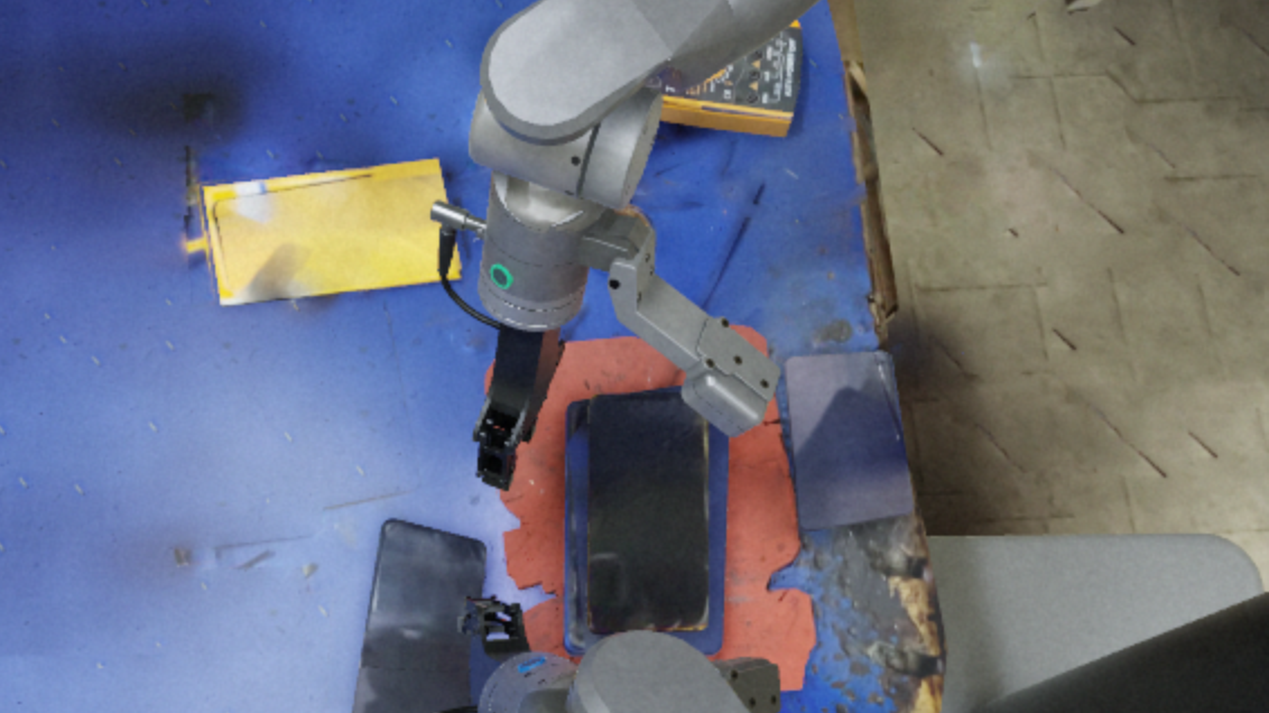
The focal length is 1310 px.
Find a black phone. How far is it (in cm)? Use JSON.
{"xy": [624, 476], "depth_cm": 85.6}
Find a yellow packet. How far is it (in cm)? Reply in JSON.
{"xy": [357, 207], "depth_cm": 94.0}
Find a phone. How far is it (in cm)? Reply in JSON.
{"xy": [579, 411], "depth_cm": 87.8}
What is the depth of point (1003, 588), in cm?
138.1
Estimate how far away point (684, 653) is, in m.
0.499
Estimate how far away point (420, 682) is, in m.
0.826
